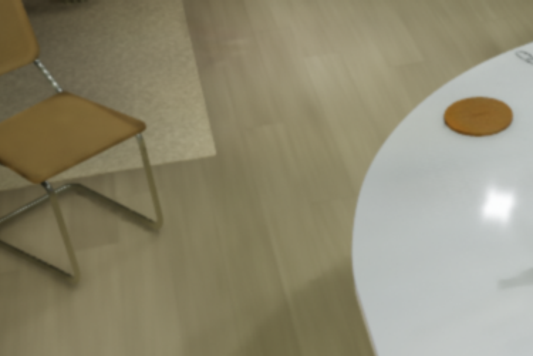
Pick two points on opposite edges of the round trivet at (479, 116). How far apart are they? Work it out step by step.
Real span ≈ 17.9 cm
Opposite edges: (443, 116), (512, 116)
Span in the image = 512 - 443 = 69 px
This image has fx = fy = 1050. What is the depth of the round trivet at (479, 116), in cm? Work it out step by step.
Distance from the camera = focal length * real span / span in the image = 1050 * 17.9 / 69 = 272.4 cm
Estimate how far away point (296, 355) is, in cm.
344.1
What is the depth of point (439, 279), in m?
2.256
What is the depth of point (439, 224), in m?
2.406
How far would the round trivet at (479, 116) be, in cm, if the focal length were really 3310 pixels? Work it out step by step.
Distance from the camera = focal length * real span / span in the image = 3310 * 17.9 / 69 = 858.7 cm
